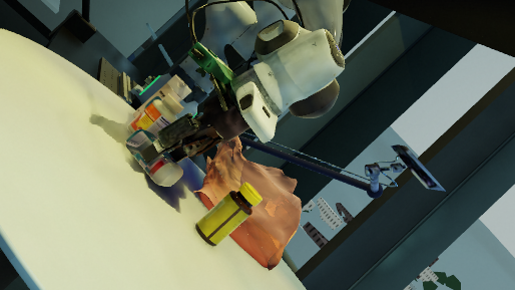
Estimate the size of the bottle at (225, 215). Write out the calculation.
True size ≈ 8.9 cm
Opposite edges: (202, 238), (245, 198)
Size in pixels = sqrt((245 - 202)^2 + (238 - 198)^2) = 59 px
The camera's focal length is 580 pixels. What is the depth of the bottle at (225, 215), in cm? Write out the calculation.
Distance = focal length * true size / size in pixels = 580 * 8.9 / 59 = 87.5 cm
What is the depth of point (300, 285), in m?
1.261
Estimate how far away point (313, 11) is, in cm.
112.7
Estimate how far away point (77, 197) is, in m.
0.628
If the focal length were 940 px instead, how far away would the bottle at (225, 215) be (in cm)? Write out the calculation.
Distance = focal length * true size / size in pixels = 940 * 8.9 / 59 = 141.8 cm
